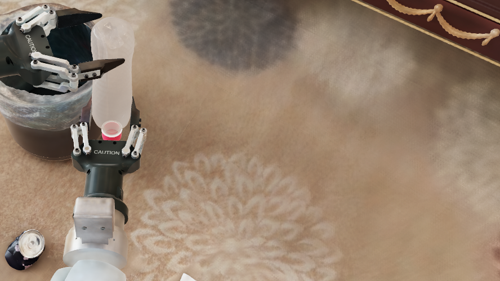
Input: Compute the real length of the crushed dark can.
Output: The longest measurement of the crushed dark can is around 3.7 in.
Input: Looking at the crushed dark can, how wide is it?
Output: The physical width of the crushed dark can comes out to 2.5 in.
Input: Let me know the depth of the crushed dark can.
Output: In camera coordinates, the crushed dark can has a depth of 40.0 in.
